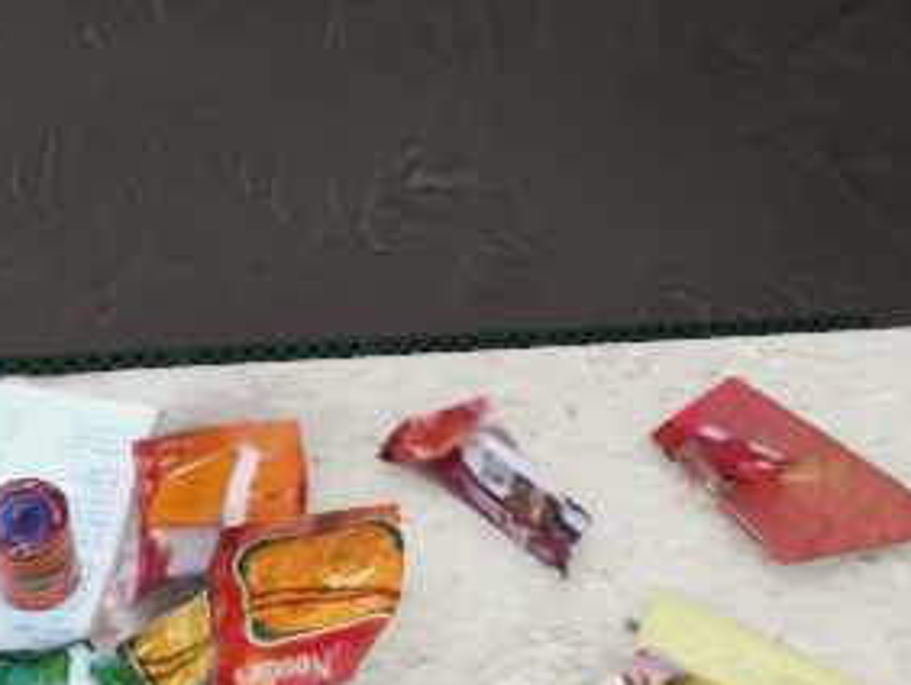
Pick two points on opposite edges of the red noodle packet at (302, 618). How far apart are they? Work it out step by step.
Real span ~ 11.2 cm
Endpoints: (210, 618), (390, 618)
Span in the image = 390 - 210 = 180 px
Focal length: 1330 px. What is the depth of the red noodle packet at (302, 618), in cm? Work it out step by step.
Depth = focal length * real span / span in the image = 1330 * 11.2 / 180 = 82.8 cm
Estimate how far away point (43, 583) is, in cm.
86.0
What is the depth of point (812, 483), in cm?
106.0
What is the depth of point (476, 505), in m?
1.001
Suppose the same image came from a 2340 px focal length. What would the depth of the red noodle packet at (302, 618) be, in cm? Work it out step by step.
Depth = focal length * real span / span in the image = 2340 * 11.2 / 180 = 145.6 cm
